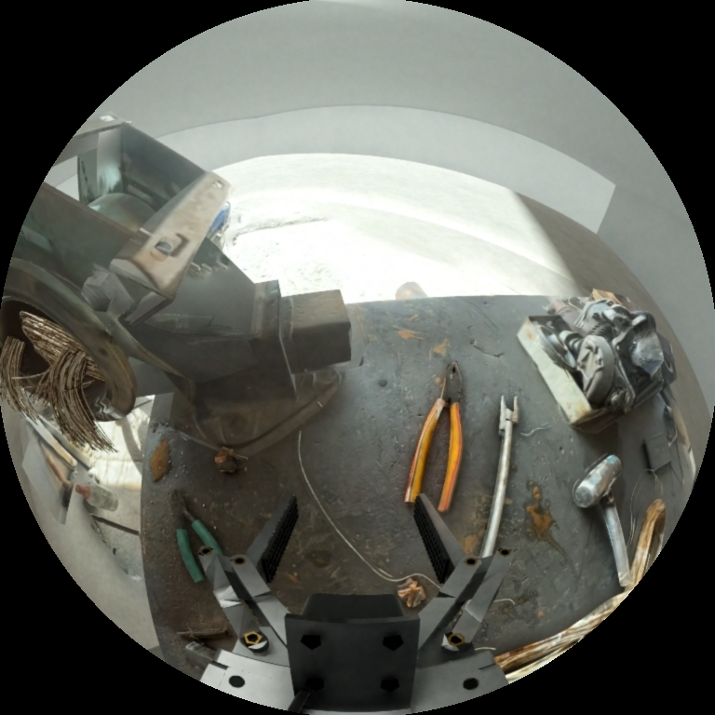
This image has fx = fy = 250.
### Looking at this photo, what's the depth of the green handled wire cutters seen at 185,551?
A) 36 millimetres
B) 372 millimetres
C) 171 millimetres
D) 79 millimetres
C) 171 millimetres

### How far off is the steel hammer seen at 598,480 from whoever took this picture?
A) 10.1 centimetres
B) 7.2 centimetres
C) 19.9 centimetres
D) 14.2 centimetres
C) 19.9 centimetres

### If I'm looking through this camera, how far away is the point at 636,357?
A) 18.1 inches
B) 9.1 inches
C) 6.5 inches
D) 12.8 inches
B) 9.1 inches

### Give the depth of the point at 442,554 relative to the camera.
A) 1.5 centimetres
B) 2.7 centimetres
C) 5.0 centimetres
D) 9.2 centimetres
D) 9.2 centimetres

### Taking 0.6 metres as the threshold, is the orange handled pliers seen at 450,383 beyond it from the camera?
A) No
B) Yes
A) No

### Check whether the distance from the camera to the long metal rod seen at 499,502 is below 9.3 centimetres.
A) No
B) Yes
A) No

